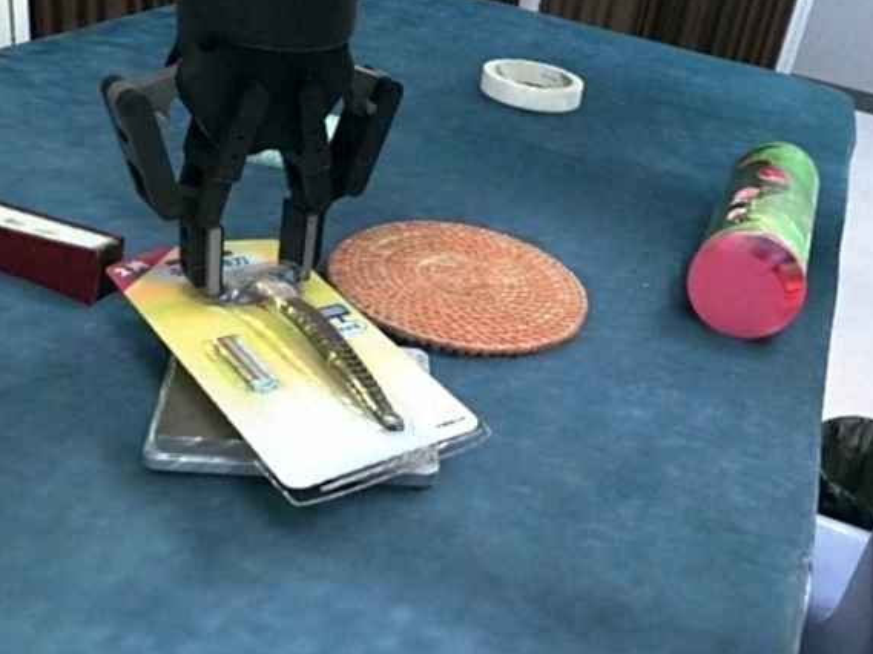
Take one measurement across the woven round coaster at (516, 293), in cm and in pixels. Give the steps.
True size ≈ 15.7 cm
Edges: (326, 267), (586, 310)
Apparent size = sqrt((586 - 326)^2 + (310 - 267)^2) = 264 px
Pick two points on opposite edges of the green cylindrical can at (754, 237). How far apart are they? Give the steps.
True size ≈ 6.7 cm
Edges: (710, 222), (808, 255)
Apparent size = sqrt((808 - 710)^2 + (255 - 222)^2) = 103 px
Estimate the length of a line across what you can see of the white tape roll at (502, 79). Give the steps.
True size ≈ 9.8 cm
Edges: (481, 75), (581, 95)
Apparent size = sqrt((581 - 481)^2 + (95 - 75)^2) = 102 px
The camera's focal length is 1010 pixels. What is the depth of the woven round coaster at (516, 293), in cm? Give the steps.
Depth = focal length * true size / apparent size = 1010 * 15.7 / 264 = 60.1 cm
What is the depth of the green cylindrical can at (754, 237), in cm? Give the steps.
Depth = focal length * true size / apparent size = 1010 * 6.7 / 103 = 65.7 cm
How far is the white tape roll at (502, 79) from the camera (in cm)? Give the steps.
Depth = focal length * true size / apparent size = 1010 * 9.8 / 102 = 97.0 cm
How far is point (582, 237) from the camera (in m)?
0.723
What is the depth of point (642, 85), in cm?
110.6
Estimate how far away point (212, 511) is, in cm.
42.0
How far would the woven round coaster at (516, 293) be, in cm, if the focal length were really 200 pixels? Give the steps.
Depth = focal length * true size / apparent size = 200 * 15.7 / 264 = 11.9 cm
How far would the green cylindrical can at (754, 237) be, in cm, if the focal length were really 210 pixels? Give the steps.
Depth = focal length * true size / apparent size = 210 * 6.7 / 103 = 13.7 cm
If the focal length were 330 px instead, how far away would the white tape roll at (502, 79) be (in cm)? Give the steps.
Depth = focal length * true size / apparent size = 330 * 9.8 / 102 = 31.7 cm
